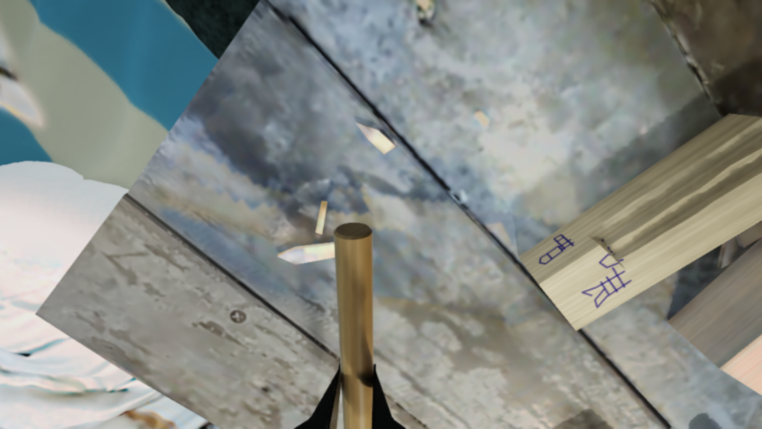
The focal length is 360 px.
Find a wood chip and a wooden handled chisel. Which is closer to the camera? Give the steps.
Wood chip: at (306, 250), depth ≈ 16.6 cm
Wooden handled chisel: at (355, 411), depth ≈ 13.6 cm
Comparison: 13.6 < 16.6
Closer: wooden handled chisel
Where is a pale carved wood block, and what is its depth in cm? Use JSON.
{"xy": [728, 196], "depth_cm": 13.3}
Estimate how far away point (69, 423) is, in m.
0.537
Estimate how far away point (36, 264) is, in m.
0.383
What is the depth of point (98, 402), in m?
0.535
